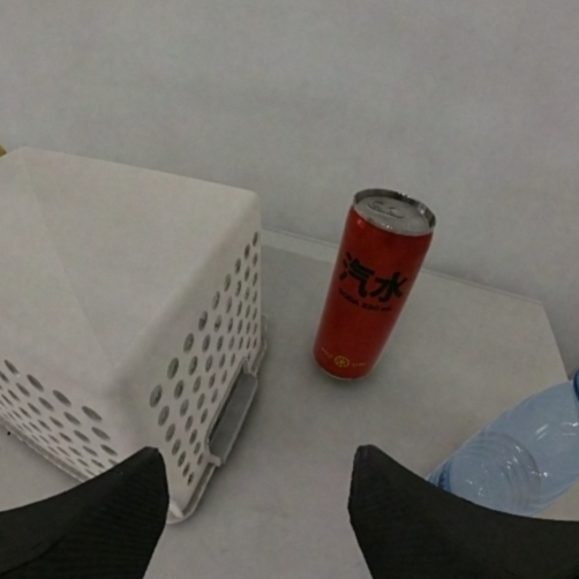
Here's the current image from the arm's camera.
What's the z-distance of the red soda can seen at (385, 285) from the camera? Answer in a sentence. The camera is 21.5 cm from the red soda can seen at (385, 285).
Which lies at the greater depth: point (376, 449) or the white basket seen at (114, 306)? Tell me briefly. Farther: the white basket seen at (114, 306)
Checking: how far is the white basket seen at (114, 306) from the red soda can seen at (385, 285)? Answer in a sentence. I get 15.4 cm.
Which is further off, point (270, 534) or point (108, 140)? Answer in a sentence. It's point (108, 140).
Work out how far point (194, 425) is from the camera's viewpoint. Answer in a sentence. The depth is 17.8 cm.
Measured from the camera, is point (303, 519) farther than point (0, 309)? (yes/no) Yes.
